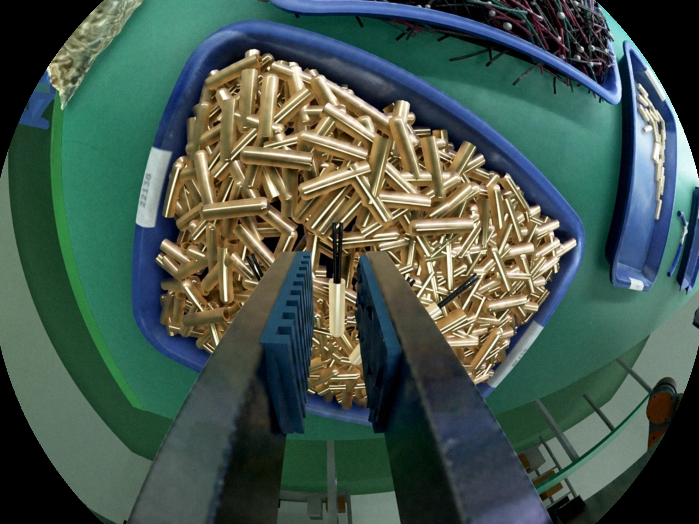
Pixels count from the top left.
Pointing the TCP at point x=435, y=131 means moving it in the image up.
In the pointing direction, the distance still to close between the jaws and the blue tray located at x=625, y=256 is 4.1 centimetres.
The lateral shift required before the jaws line up with the shiny sleeve located at x=487, y=307 is 6.4 centimetres to the right.
Distance from the fingertips to the cream cylindrical component located at x=336, y=318: 1.9 centimetres.
Looking through the wrist camera, the vertical separation between the gripper's forward line and the shiny sleeve located at x=487, y=307 is 1.7 centimetres down.
